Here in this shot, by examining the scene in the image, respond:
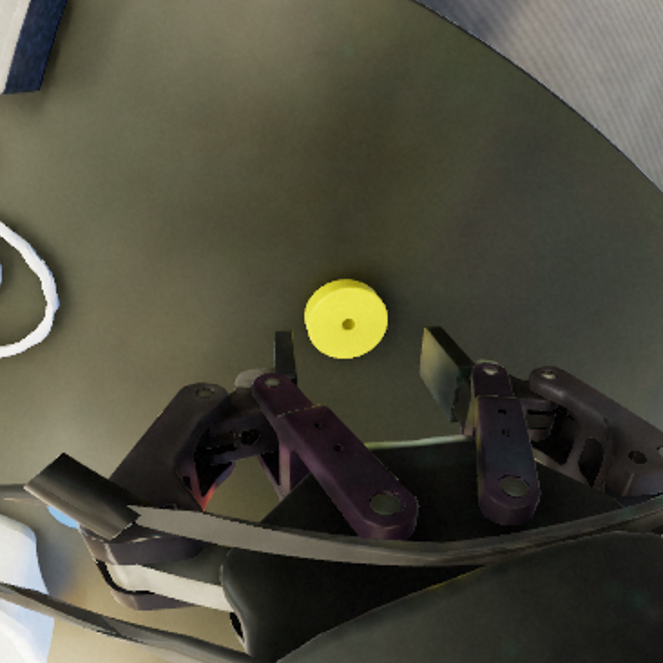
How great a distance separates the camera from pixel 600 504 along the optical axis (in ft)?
0.256

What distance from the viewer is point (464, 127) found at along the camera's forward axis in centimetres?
16.8

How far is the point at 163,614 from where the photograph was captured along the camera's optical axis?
0.376 metres

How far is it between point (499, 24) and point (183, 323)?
36.74 inches

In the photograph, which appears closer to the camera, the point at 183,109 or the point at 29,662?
the point at 183,109

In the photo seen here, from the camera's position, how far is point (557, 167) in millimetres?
180

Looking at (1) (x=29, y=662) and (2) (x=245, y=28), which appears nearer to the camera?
(2) (x=245, y=28)

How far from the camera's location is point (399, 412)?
0.244m

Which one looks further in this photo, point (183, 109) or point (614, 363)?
point (614, 363)

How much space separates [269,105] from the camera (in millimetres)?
156

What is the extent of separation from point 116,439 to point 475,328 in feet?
0.694

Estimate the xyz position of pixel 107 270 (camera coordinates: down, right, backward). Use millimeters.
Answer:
(-26, -102, -184)

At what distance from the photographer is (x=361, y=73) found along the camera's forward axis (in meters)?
0.153

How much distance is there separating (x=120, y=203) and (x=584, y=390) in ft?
0.616

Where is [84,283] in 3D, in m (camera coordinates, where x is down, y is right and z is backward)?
(-0.021, -0.117, -0.186)

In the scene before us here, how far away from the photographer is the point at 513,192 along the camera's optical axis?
18.5 cm

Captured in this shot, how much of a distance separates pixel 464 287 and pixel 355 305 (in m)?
0.057
